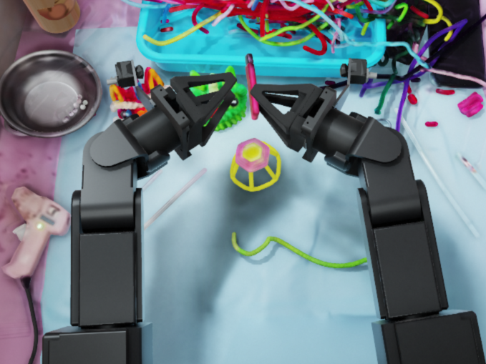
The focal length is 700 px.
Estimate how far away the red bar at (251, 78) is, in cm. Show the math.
Actual size: about 8.8 cm
Endpoints: (248, 53), (256, 120)
Size in the image = sqrt((256 - 248)^2 + (120 - 53)^2) = 67 px
Distance from the camera = focal length * actual size / size in the image = 700 * 8.8 / 67 = 91.9 cm
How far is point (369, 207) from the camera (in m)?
0.81
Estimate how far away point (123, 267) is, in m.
0.78
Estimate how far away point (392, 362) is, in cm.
75.5
